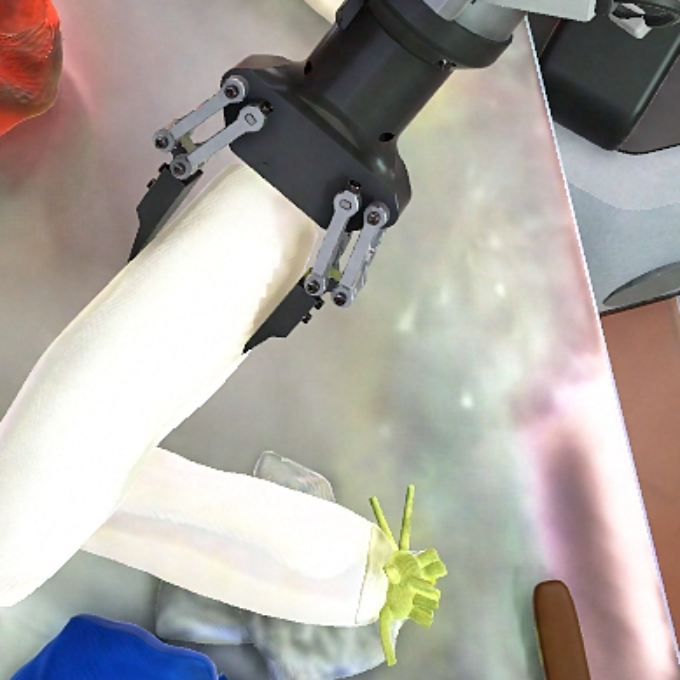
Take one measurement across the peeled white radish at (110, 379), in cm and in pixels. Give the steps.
Actual size ≈ 6.8 cm
Opposite edges: (58, 335), (171, 431)
Apparent size = √((171 − 58)² + (431 − 335)²) = 148 px
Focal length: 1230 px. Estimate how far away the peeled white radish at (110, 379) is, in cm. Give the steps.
Distance from the camera = focal length × actual size ÷ apparent size = 1230 × 6.8 ÷ 148 = 56.5 cm
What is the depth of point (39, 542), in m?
0.542
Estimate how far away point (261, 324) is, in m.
0.571
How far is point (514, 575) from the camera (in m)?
0.759
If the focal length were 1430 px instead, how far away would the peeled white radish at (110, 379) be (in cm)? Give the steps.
Distance from the camera = focal length × actual size ÷ apparent size = 1430 × 6.8 ÷ 148 = 65.7 cm
